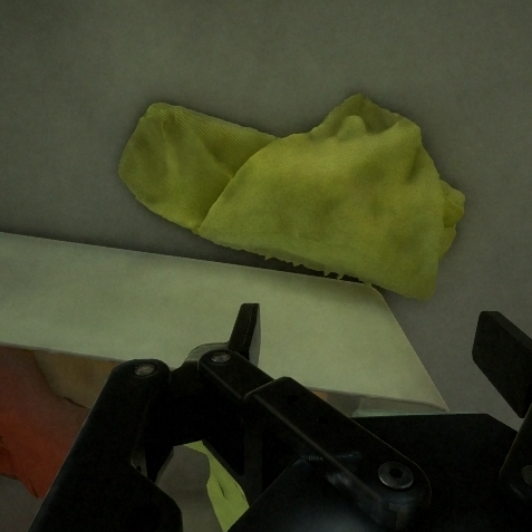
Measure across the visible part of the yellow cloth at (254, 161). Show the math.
Physical size ≈ 24.2 cm
Opposite edges: (135, 130), (462, 216)
Size in pixels = sqrt((462 - 135)^2 + (216 - 130)^2) = 338 px
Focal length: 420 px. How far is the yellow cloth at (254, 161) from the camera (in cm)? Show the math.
Depth = focal length * physical size / size in pixels = 420 * 24.2 / 338 = 30.1 cm
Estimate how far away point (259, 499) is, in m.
0.075
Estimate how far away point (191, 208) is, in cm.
31.4
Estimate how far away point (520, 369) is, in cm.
13.1
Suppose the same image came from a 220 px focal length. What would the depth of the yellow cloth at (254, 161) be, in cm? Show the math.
Depth = focal length * physical size / size in pixels = 220 * 24.2 / 338 = 15.8 cm
